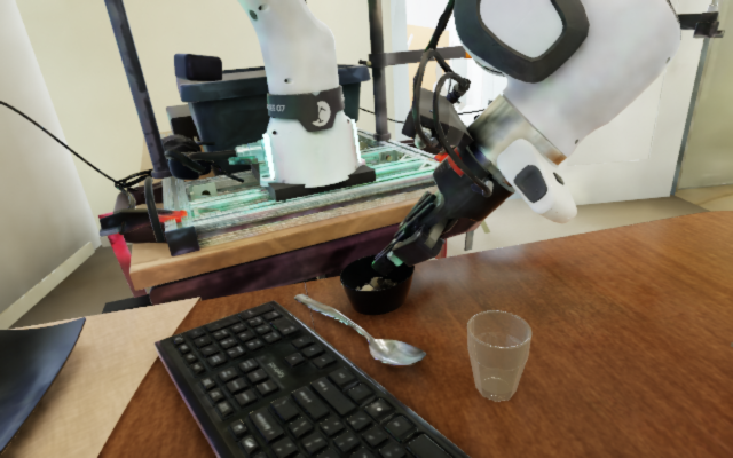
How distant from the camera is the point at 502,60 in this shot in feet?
1.17

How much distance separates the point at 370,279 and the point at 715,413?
1.149ft

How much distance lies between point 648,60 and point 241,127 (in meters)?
0.66

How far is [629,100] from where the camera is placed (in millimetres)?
356

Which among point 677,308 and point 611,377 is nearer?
point 611,377

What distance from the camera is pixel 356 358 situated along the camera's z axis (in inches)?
16.71

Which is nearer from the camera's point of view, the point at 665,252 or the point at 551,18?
the point at 551,18

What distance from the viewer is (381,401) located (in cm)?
35.1

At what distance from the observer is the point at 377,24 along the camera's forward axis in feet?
2.89

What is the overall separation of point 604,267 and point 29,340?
2.171 ft

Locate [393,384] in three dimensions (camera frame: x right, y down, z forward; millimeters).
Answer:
(25, 142, 389)

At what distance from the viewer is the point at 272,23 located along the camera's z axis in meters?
0.58

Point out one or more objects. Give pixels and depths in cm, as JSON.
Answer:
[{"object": "clear cup", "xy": [488, 332], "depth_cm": 37.8}, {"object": "small black block", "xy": [183, 69], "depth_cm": 82.7}, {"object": "metal spoon", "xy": [386, 354], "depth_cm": 42.4}]

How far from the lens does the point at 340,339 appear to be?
454 millimetres

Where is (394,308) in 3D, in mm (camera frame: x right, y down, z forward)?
(32, 92, 492)

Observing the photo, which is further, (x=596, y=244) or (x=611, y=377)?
(x=596, y=244)

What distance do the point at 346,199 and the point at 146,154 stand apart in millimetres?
831

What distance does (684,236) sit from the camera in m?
0.61
